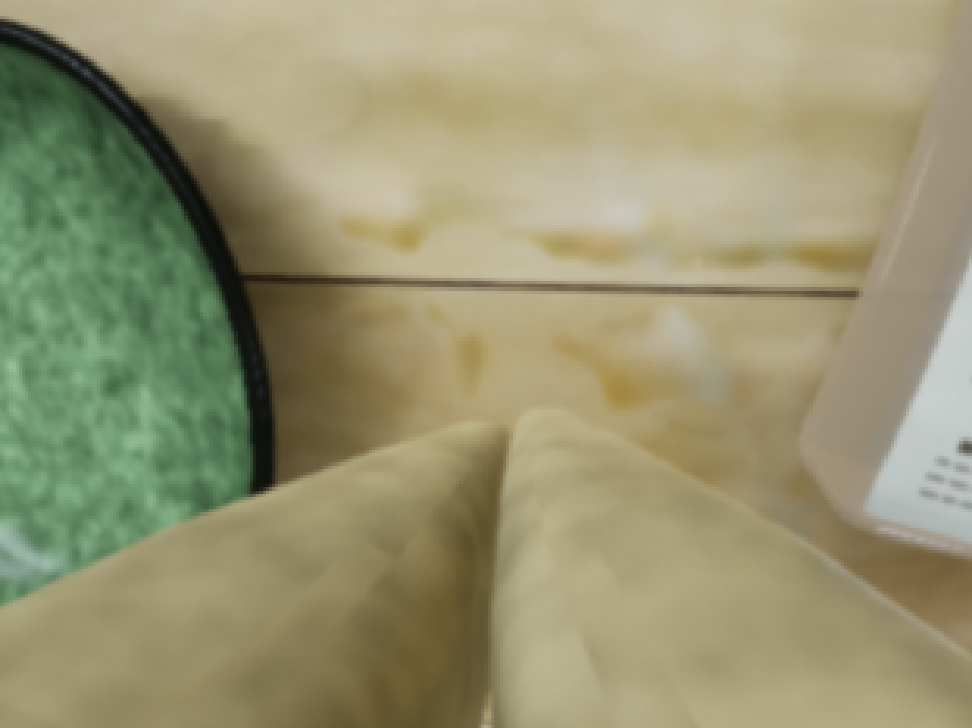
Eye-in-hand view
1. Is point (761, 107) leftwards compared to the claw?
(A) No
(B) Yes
A
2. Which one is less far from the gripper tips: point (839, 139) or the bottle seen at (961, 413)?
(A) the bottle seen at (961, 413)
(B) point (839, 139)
A
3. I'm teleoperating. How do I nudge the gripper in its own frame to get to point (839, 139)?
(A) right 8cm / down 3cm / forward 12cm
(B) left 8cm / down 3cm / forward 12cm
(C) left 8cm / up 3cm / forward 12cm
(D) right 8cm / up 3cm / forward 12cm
D
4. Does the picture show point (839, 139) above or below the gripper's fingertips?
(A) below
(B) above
B
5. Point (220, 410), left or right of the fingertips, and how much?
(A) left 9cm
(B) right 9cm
A
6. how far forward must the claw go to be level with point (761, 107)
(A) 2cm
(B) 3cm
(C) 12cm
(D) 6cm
C
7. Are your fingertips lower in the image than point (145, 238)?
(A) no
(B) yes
B
